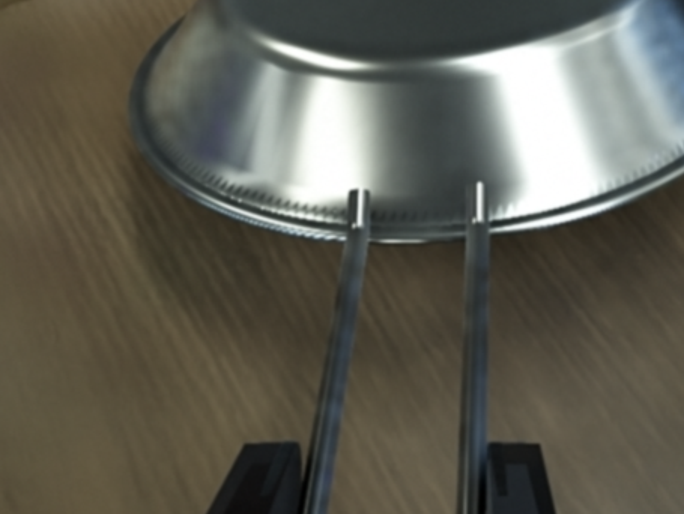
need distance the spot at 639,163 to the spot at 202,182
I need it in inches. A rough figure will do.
3 inches
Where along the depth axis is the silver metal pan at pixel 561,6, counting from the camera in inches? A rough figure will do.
7 inches
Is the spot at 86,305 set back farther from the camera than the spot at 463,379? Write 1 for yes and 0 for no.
1
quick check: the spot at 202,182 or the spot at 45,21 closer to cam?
The spot at 202,182
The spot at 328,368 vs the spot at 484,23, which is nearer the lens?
The spot at 328,368
